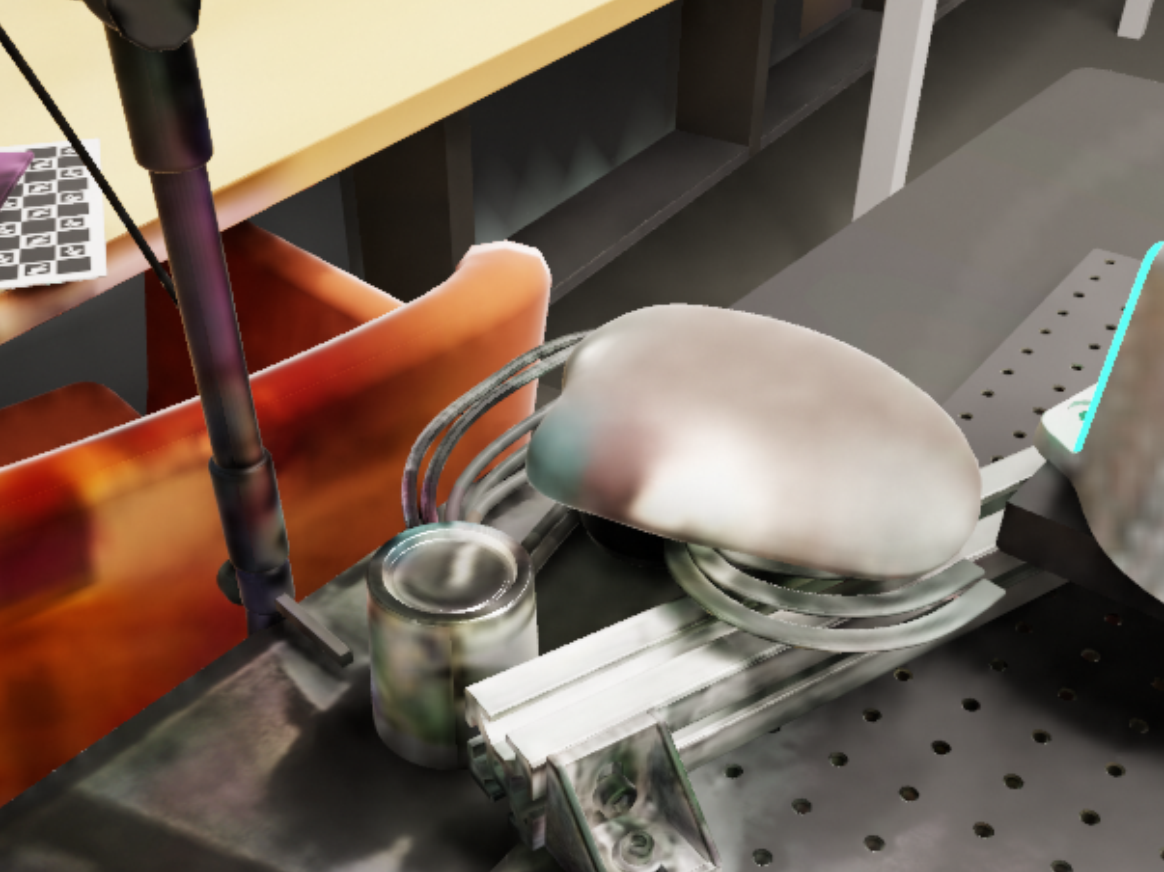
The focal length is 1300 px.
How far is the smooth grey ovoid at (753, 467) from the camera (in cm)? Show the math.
Physical span ~ 16.8 cm
Endpoints: (563, 372), (1005, 593)
Span in the image = sqrt((1005 - 563)**2 + (593 - 372)**2) = 494 px
Distance = focal length * physical span / span in the image = 1300 * 16.8 / 494 = 44.2 cm
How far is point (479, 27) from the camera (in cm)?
108.3
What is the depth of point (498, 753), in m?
0.390
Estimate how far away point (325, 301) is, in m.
0.987
